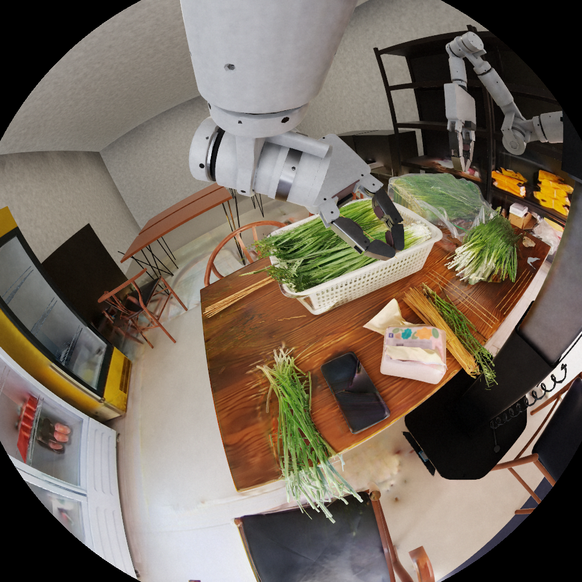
Find the distance between the loose green onion leaves near (x=448, y=314) and the camera. Use m.
0.429 m.
How far away does the black phone near (x=352, y=375) sit from the point where this was shot? Use m.
0.412 m.
Depth reading at the point at (x=352, y=205)? Use m.
0.630 m.
Compute the norm of the vector from the white plastic basket near (x=380, y=278) to the black phone near (x=352, y=375). Use m.
0.243 m.
